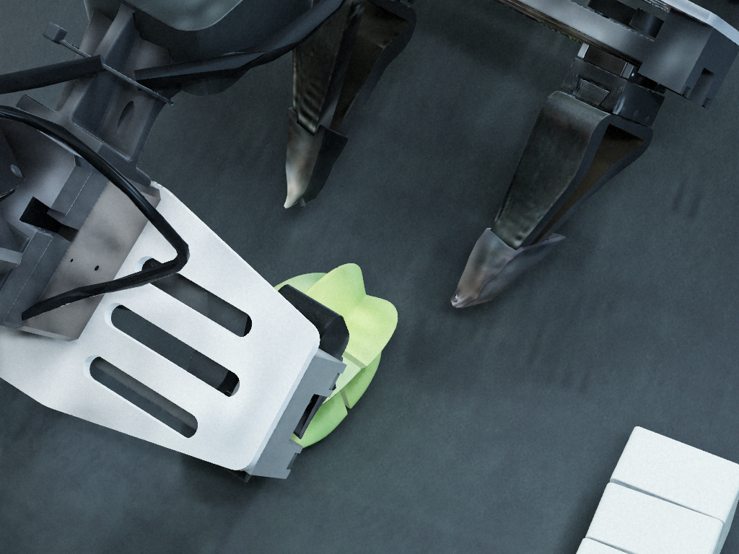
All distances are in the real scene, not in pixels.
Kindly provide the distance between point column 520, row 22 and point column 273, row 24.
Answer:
about 29.6 cm
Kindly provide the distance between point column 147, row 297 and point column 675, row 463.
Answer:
about 18.5 cm
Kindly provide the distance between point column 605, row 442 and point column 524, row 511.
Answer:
about 3.9 cm
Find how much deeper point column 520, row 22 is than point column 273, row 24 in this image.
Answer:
about 28.1 cm
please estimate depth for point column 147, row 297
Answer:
about 50.9 cm
